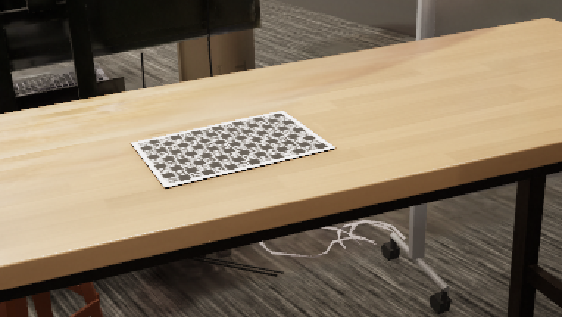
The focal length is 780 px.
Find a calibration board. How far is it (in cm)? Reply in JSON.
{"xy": [264, 143], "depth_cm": 132.9}
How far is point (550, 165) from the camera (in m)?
1.311
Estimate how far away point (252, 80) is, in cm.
165.2
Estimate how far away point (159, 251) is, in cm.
109.8
